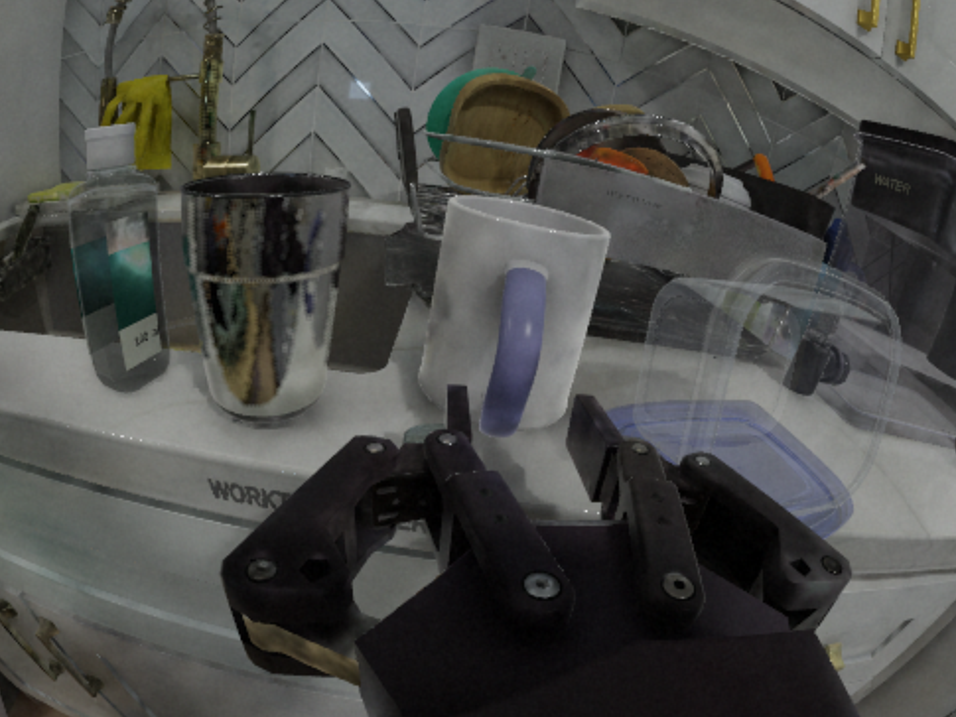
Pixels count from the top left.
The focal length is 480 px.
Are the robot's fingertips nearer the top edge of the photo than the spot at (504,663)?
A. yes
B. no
A
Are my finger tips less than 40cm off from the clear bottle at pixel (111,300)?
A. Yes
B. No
A
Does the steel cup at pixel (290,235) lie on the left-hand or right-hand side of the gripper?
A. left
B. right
A
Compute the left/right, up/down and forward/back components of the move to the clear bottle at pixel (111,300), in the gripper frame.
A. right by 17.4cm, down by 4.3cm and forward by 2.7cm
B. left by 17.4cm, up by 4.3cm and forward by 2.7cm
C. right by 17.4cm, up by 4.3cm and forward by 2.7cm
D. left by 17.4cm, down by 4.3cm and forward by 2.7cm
B
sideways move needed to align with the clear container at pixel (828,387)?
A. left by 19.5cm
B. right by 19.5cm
B
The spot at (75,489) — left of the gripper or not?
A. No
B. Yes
B
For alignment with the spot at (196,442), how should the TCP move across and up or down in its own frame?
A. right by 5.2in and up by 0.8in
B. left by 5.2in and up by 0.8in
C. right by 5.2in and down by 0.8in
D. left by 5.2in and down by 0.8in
D
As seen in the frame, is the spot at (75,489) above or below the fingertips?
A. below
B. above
A
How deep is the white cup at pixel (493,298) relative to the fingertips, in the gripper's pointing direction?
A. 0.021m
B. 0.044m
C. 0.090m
B
